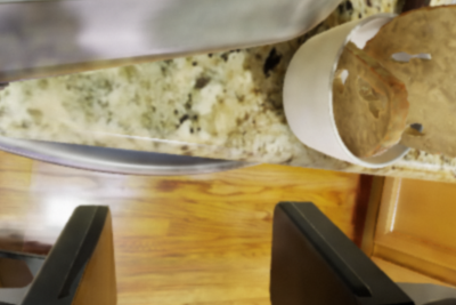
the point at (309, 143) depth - 34 cm
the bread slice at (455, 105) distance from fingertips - 28 cm
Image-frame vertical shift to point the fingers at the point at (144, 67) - up
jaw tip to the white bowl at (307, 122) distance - 26 cm
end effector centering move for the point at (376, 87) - right by 12 cm / up by 2 cm
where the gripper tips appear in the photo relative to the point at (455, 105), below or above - below
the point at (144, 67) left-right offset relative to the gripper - left by 2 cm
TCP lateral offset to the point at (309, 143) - right by 10 cm
